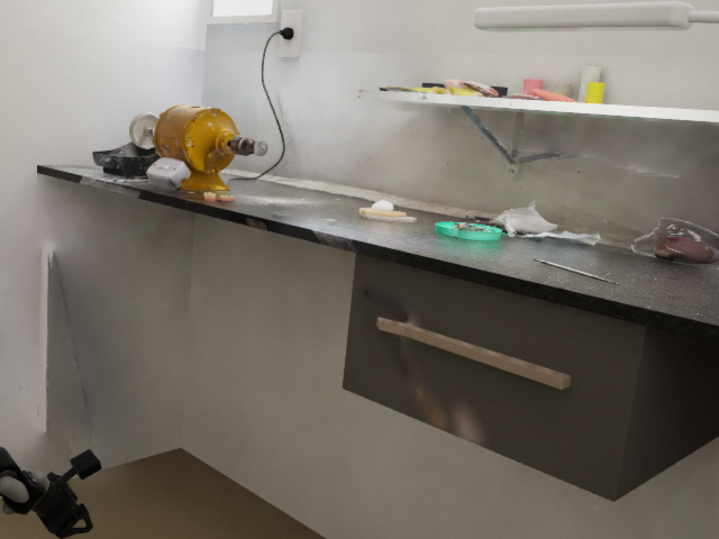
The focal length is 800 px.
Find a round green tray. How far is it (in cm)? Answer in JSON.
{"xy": [454, 233], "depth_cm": 134.0}
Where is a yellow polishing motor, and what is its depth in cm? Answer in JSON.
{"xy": [209, 130], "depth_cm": 166.6}
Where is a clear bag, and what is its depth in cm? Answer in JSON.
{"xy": [663, 241], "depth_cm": 129.6}
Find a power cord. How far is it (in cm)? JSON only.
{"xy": [287, 33], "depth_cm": 197.5}
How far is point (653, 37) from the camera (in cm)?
135.5
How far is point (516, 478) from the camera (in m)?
1.618
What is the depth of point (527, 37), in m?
1.527
